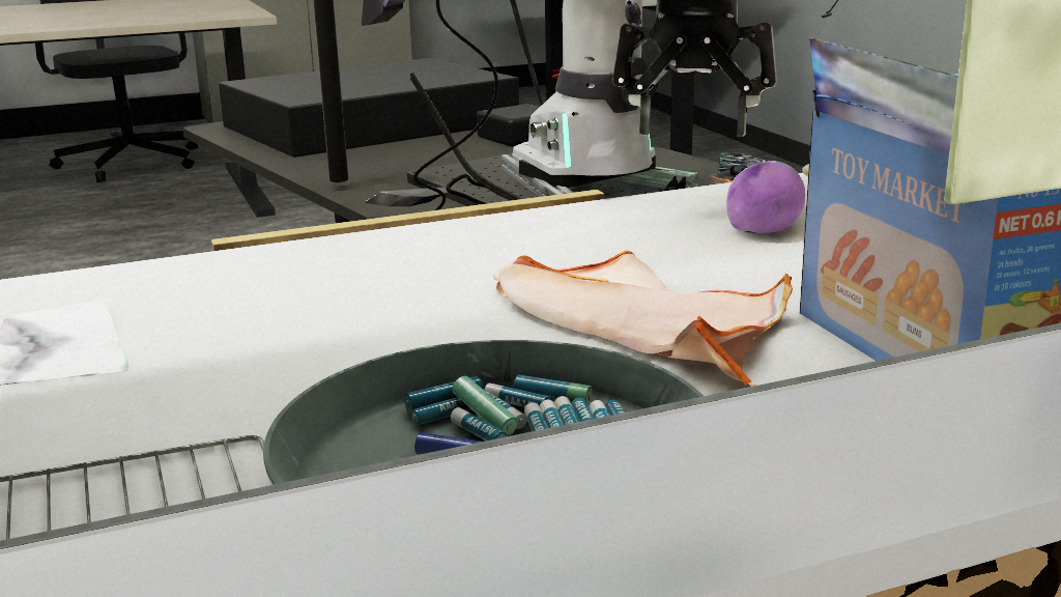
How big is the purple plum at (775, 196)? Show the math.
True size ≈ 7.3 cm
Edge pixels: (726, 196), (805, 196)
Size in pixels = 805 - 726 = 79 px
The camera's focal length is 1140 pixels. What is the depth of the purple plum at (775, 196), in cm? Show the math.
Depth = focal length · true size / size in pixels = 1140 · 7.3 / 79 = 105.3 cm
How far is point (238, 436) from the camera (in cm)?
70.2
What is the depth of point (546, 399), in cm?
72.1
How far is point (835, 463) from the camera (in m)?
0.554
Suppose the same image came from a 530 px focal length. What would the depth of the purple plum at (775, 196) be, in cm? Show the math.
Depth = focal length · true size / size in pixels = 530 · 7.3 / 79 = 49.0 cm
